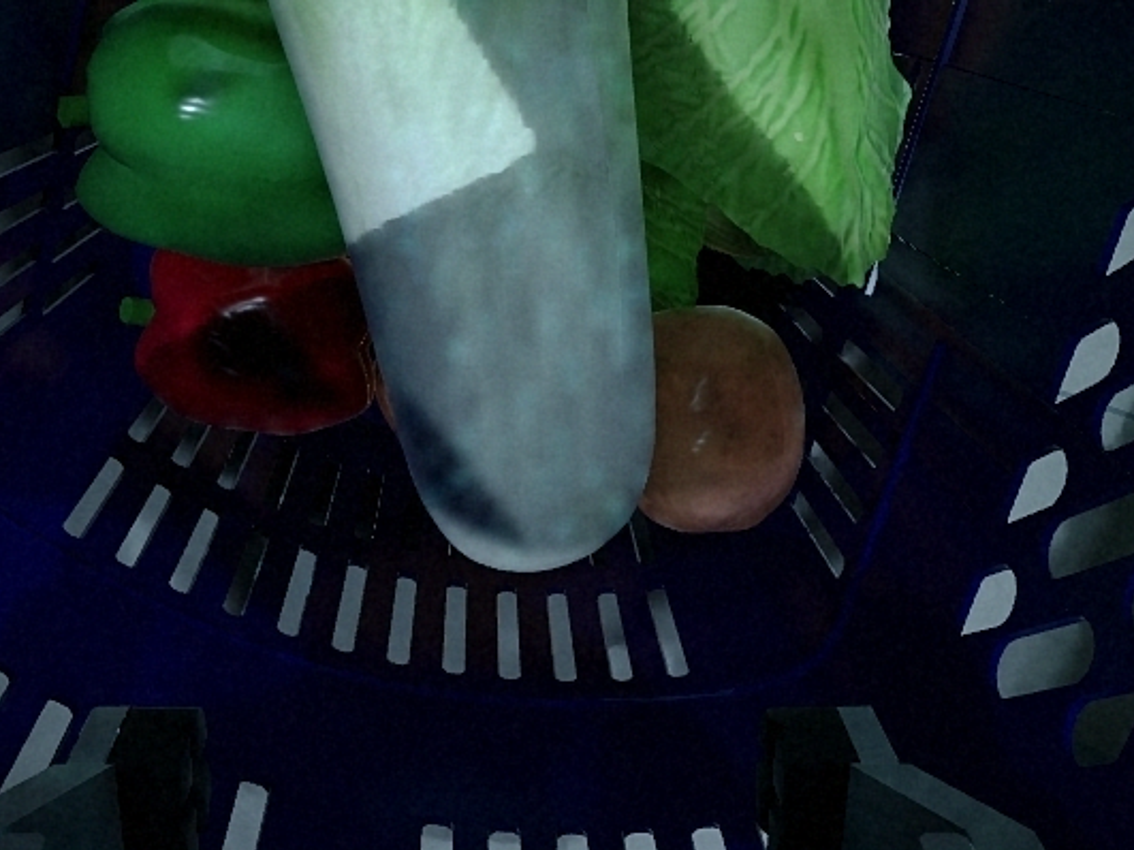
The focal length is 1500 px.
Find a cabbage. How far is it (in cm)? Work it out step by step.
Location: (511, 167)
Edges: (358, 289), (646, 266)
Size in pixels = sqrt((646 - 358)^2 + (289 - 266)^2) = 289 px
Physical size ≈ 6.7 cm
Distance from the camera = focal length * physical size / size in pixels = 1500 * 6.7 / 289 = 34.8 cm
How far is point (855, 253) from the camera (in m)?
0.381
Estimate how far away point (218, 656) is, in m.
0.371
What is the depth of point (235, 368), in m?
0.419
